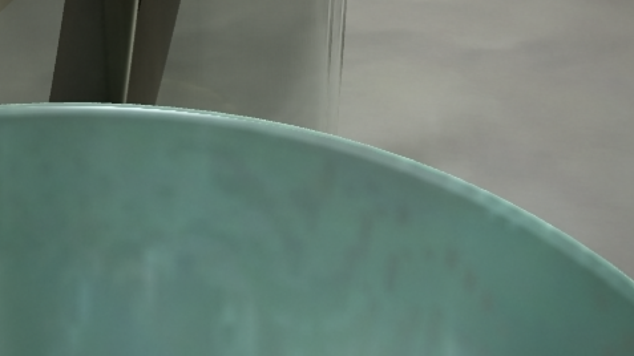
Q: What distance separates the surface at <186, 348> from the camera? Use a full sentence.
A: The z-distance from the camera to the surface at <186, 348> is 15.6 centimetres.
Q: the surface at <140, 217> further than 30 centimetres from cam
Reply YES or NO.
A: NO
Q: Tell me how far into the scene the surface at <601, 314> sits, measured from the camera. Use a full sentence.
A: The estimated depth of the surface at <601, 314> from the camera is 11.6 centimetres.
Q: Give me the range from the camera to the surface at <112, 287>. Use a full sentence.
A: From where the picture was taken, the surface at <112, 287> is about 15.5 centimetres away.
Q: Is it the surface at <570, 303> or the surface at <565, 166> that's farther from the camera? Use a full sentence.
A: Out of the surface at <570, 303> and the surface at <565, 166>, the one further from the camera is the surface at <565, 166>.
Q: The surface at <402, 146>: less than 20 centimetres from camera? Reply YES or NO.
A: NO
